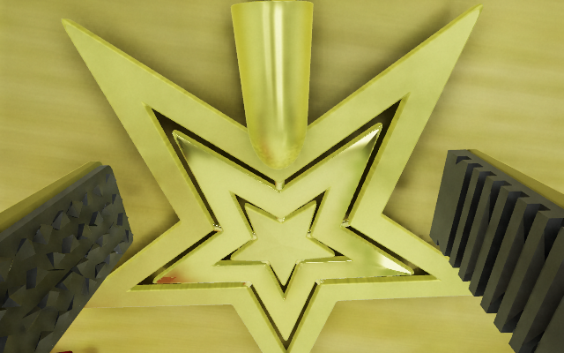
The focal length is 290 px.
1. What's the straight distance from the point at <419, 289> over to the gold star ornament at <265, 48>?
94 mm.
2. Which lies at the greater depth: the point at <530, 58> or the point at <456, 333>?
The point at <456, 333>.
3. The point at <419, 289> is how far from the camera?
102 mm.
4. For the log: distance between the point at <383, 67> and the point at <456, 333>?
109 mm.
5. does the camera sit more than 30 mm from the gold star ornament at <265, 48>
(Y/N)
Y.
